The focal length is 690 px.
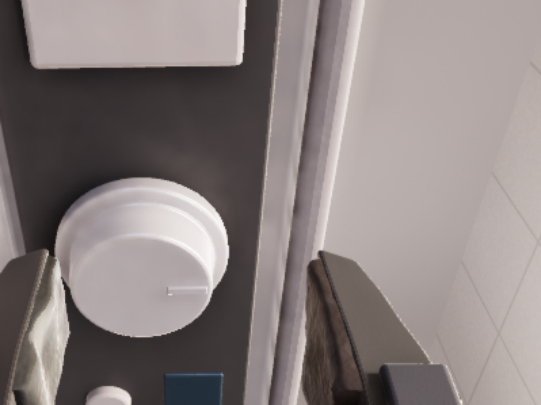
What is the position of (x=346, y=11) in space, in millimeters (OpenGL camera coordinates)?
(17, 44, -165)

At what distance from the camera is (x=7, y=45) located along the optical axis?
0.514ft

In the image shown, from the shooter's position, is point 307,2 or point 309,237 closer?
point 307,2

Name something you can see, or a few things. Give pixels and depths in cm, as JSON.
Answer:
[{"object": "grey laundry machine dial", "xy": [159, 236], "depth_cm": 17.4}]

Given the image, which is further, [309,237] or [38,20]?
[309,237]

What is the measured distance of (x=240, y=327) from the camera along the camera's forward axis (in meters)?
0.225

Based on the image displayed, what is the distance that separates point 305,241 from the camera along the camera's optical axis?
207mm

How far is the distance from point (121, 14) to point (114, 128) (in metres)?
0.032

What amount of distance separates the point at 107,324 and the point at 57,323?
0.197 feet

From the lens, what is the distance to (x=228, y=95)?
17.3cm

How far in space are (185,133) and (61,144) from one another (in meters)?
0.032

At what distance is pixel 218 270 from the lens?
0.200 m

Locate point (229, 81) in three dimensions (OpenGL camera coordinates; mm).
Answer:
(-10, 30, -171)

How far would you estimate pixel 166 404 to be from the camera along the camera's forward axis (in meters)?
0.244

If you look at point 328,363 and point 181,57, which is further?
point 181,57

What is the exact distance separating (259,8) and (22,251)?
10.0 cm

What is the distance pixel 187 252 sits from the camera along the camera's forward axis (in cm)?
17.8

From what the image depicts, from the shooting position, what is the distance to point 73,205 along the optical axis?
184mm
